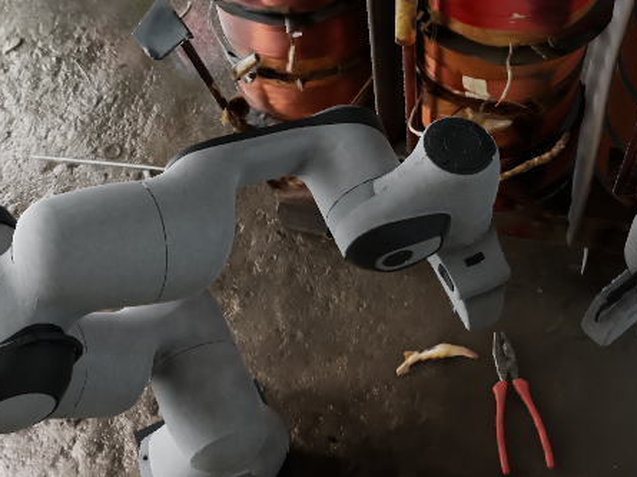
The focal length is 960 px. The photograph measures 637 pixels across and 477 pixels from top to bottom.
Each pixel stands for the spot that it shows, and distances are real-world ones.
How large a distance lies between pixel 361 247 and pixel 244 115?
1.390ft

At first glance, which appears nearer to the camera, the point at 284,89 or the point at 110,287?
the point at 110,287

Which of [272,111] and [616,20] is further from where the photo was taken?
[272,111]

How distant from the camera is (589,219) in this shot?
1403 mm

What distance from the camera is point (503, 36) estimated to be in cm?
109.2

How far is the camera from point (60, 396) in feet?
2.61

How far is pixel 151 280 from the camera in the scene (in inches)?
31.36

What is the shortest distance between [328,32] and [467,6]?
18.7 cm

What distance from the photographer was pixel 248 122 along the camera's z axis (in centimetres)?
135.3

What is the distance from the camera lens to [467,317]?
3.480 feet

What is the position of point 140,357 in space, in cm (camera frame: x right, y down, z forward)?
(-18.4, 12.3, 97.9)

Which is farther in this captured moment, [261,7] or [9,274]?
[261,7]

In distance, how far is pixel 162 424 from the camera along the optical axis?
1421mm

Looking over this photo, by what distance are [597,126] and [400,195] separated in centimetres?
35.9

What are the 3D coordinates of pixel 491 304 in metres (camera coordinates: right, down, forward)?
(0.189, 0.072, 1.057)

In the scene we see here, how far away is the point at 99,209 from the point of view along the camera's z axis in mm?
778

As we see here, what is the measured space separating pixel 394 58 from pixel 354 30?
12.9 cm
